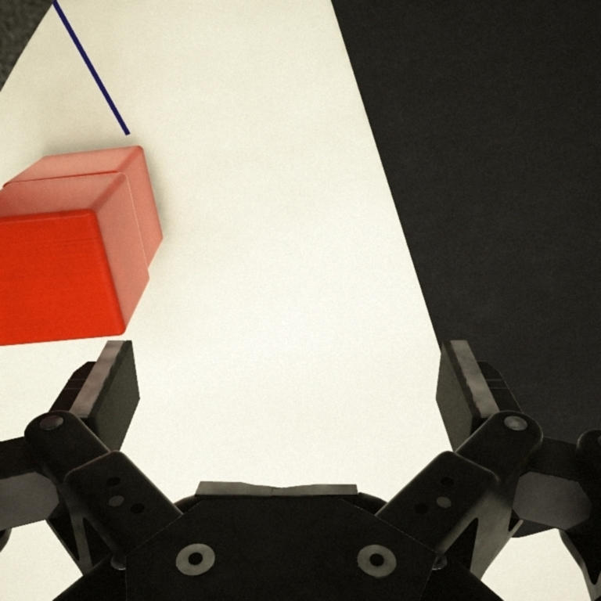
Question: am I lined up on point x=314, y=64 to within 2 in
True or false?
Answer: false

Question: am I lined up on point x=404, y=184 to within 0.91 in
True or false?
Answer: false

Question: Looking down from my wrist, is point x=16, y=559 off to my left? True or false?
Answer: true

Question: How far in front of the tool tip does point x=314, y=64 sit along the tool axis, ignoring sideways offset? Use a full sentence.
Answer: In the pointing direction, the distance still to close between the jaws and point x=314, y=64 is 5.0 in.

Question: Tell me how much farther the gripper must advance to line up with point x=16, y=559. Use a full sentence.
Answer: Projected onto the approach axis, the distance from the fingertips to point x=16, y=559 comes to 5.0 in.

Question: From the wrist camera's point of view, how high or low is point x=16, y=559 relative to the gripper's aim? Use a full sentence.
Answer: From the hand camera's perspective, point x=16, y=559 is offset from the gripper centerline by 9.7 in down.

Question: What is the remaining forward travel for the fingers to reach point x=404, y=184? Use a full sentence.
Answer: The forward distance from the fingertips along the tool axis to point x=404, y=184 is 5.0 in.

